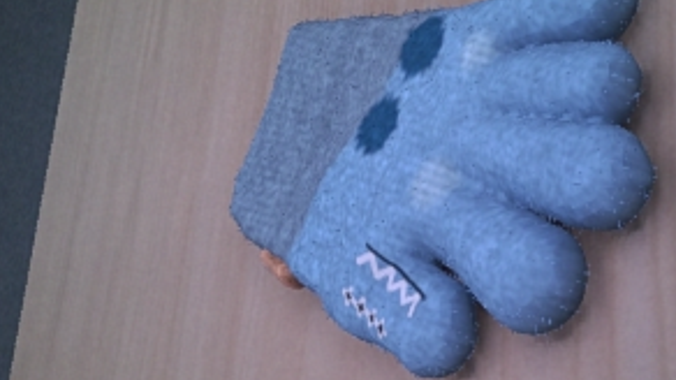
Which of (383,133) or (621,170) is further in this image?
(383,133)

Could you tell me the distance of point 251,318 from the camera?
0.338 metres

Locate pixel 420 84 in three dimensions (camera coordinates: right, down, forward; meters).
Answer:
(0.017, -0.022, 0.287)

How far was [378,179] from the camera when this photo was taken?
286 millimetres

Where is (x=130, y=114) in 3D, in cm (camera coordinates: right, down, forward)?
(-6.4, -2.3, 43.1)

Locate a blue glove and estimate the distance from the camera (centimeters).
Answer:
[362, 123], 30.0 centimeters

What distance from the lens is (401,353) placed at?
0.268 m

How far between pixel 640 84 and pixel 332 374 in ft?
0.324

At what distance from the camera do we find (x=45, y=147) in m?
2.183

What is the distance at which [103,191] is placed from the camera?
43.0 centimetres

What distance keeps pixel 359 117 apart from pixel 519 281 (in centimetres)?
7.2

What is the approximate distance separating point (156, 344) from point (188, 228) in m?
0.032

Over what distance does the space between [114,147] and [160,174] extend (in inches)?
1.49

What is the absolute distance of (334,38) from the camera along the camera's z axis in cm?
32.1

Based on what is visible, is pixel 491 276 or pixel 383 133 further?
pixel 383 133

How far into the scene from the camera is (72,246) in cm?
43.5

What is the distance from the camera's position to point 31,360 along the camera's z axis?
434 millimetres

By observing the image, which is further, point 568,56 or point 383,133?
point 383,133
